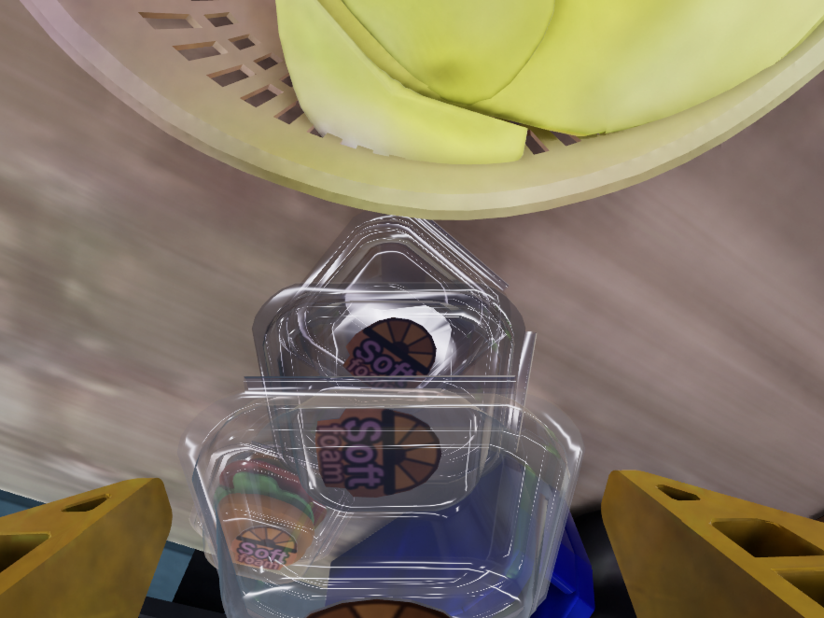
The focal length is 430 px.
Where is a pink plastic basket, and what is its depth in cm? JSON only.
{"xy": [89, 25], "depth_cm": 8.7}
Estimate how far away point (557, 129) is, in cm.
11.7
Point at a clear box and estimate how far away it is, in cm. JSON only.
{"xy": [485, 494], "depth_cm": 7.3}
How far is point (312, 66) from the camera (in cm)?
11.4
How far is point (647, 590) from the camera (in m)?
0.08
